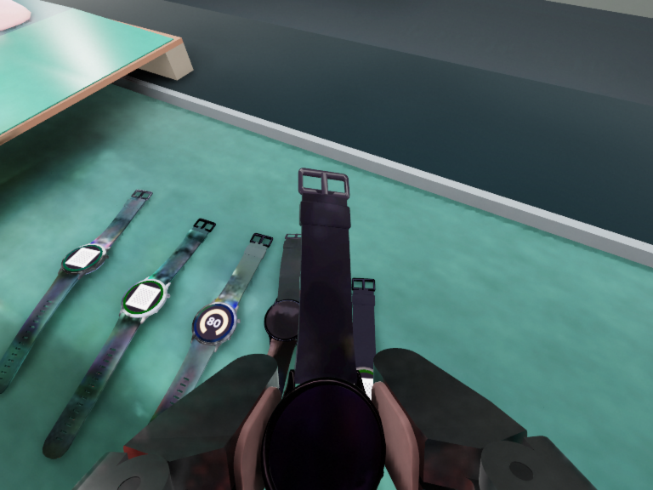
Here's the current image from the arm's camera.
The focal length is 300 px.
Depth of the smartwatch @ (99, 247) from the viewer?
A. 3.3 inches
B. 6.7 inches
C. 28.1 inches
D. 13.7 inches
D. 13.7 inches
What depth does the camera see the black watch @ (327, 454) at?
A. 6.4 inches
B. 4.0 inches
B. 4.0 inches
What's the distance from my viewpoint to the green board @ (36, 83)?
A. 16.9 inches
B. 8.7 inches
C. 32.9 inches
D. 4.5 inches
A. 16.9 inches
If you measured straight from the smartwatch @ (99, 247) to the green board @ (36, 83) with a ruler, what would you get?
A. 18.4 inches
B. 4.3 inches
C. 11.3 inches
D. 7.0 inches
C. 11.3 inches
